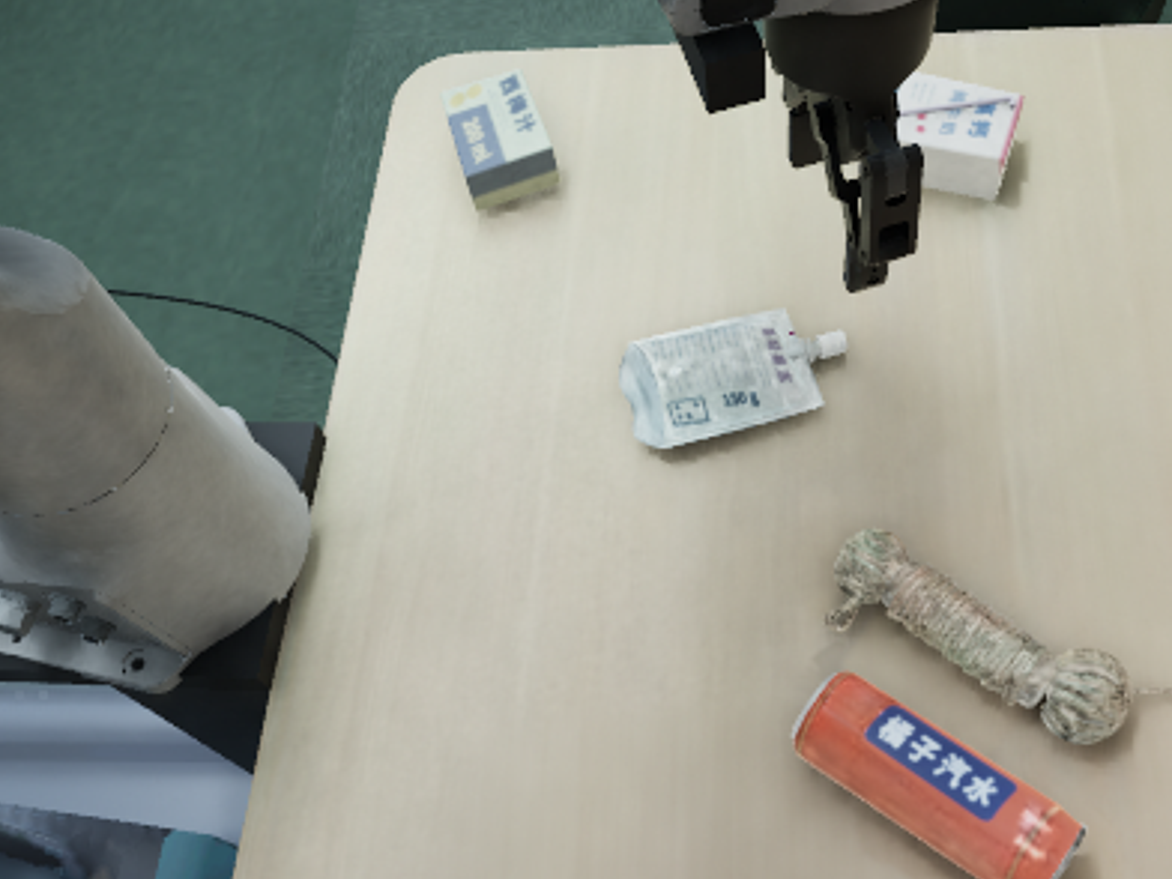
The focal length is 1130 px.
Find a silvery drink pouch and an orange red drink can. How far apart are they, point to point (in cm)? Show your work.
Silvery drink pouch: pixel (692, 408), depth ~ 68.5 cm
Orange red drink can: pixel (925, 763), depth ~ 55.1 cm
Gap in the image plane ~ 22.4 cm
Depth gap = 68.5 - 55.1 = 13.4 cm
Total distance = sqrt(gap in the image plane**2 + depth gap**2) = sqrt(22.4**2 + 13.4**2) = 26.1 cm
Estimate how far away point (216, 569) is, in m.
0.618
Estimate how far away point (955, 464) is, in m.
0.680
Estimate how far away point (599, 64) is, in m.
0.849
